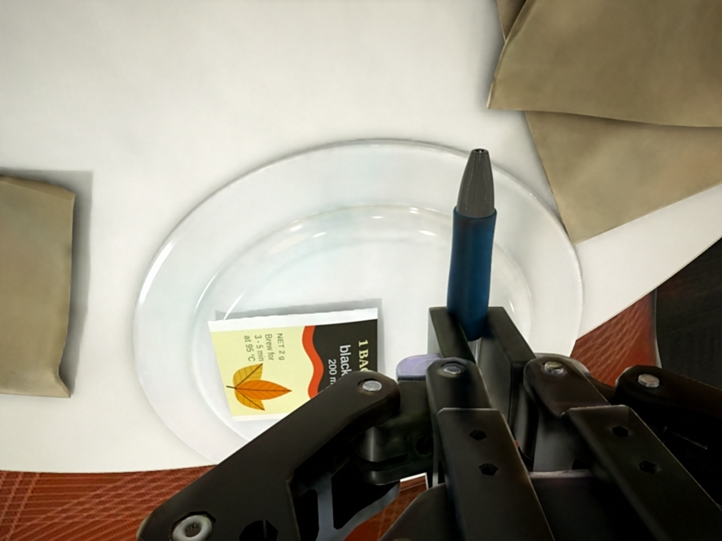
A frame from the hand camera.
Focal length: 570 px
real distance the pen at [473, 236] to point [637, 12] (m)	0.088
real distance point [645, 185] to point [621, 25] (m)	0.067
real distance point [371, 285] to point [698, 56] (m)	0.131
